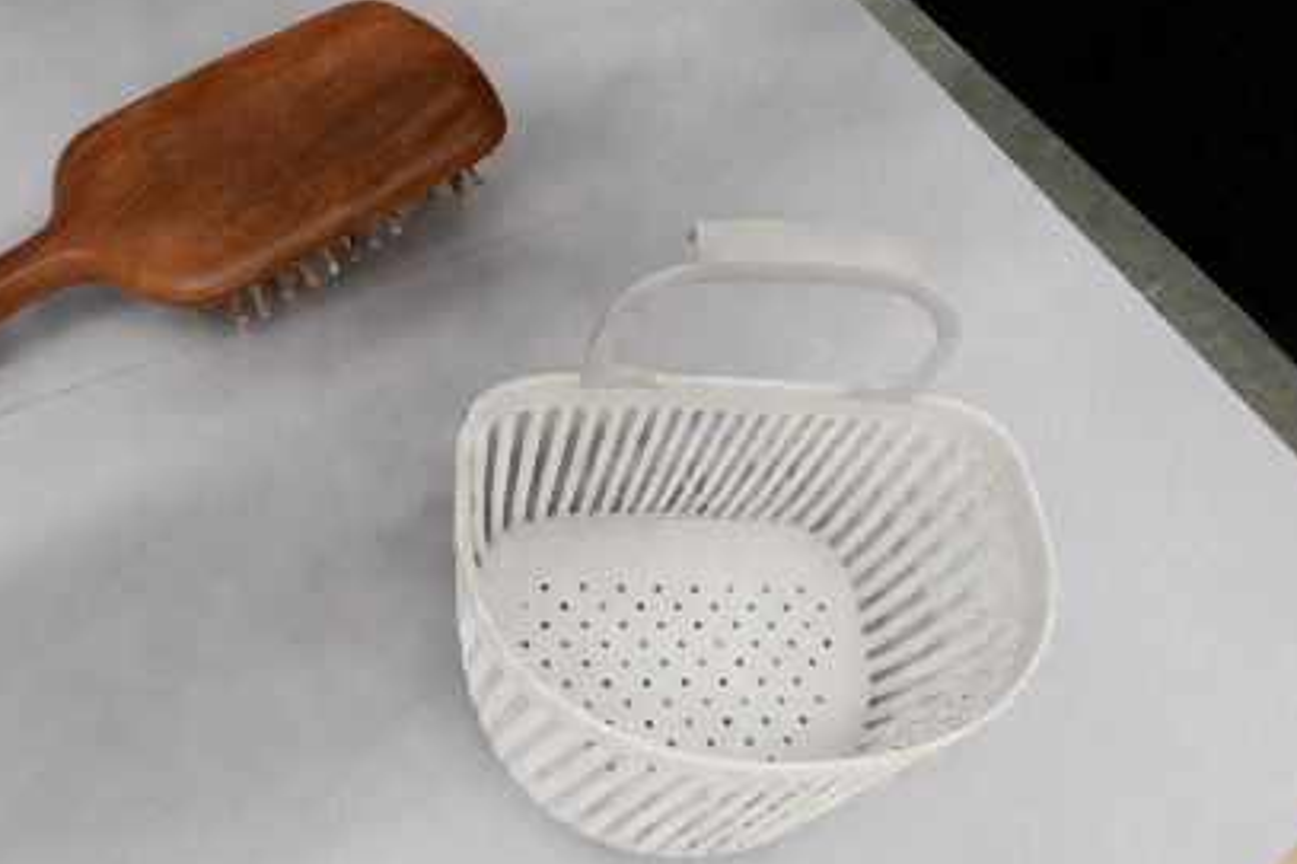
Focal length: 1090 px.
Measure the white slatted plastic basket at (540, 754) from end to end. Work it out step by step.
True span ≈ 13.9 cm
Opposite edges: (465, 672), (971, 405)
Span in the image = √((971 − 465)² + (672 − 405)²) = 572 px
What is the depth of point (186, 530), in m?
0.302
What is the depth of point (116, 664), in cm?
27.8
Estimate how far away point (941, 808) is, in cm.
30.9
